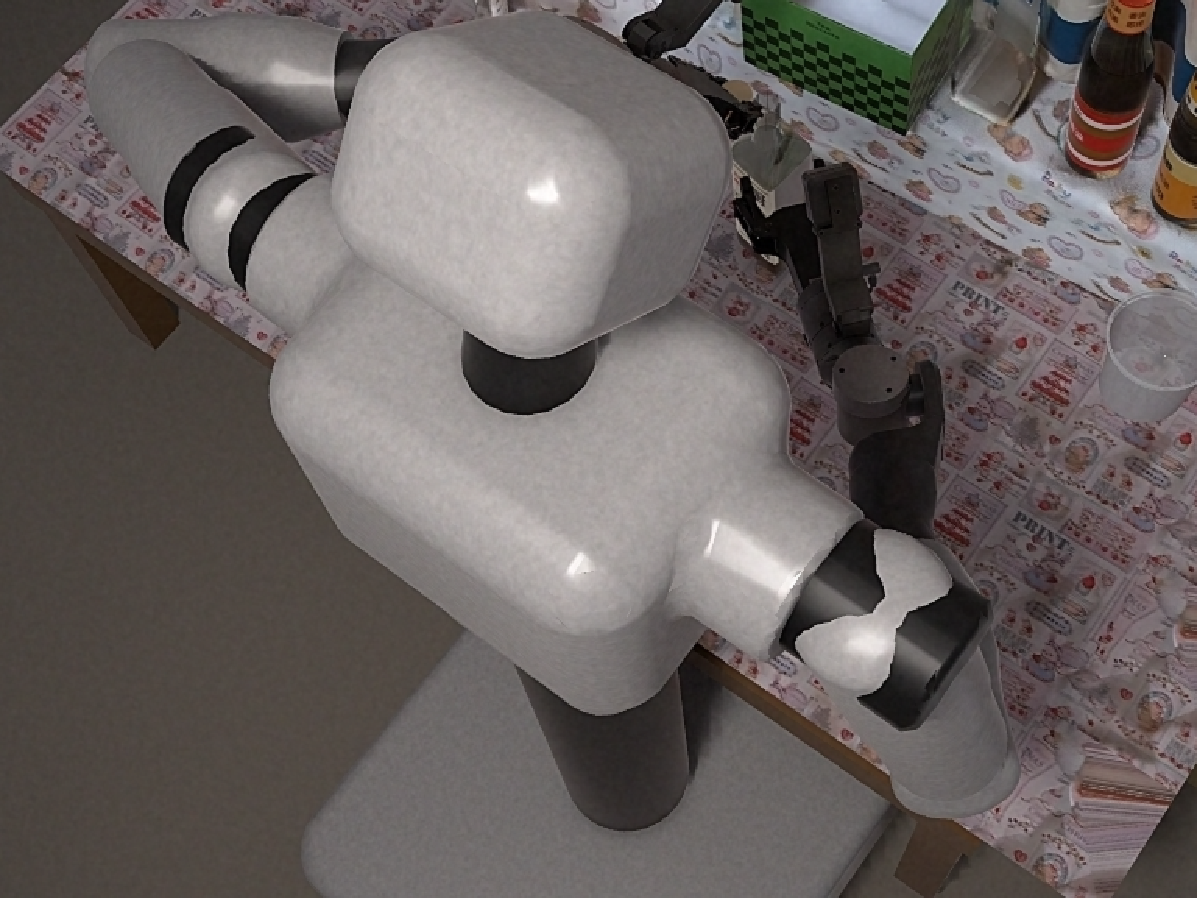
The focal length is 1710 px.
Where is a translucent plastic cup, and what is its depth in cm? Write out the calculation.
Position in the image: (1179, 340)
Edge pixels: (1111, 314), (1193, 389)
Span in pixels = sqrt((1193 - 1111)^2 + (389 - 314)^2) = 111 px
True span ≈ 10.1 cm
Distance from the camera = focal length * true span / span in pixels = 1710 * 10.1 / 111 = 155.6 cm
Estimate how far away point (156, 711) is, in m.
2.102
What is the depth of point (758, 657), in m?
0.915
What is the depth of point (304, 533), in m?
2.183
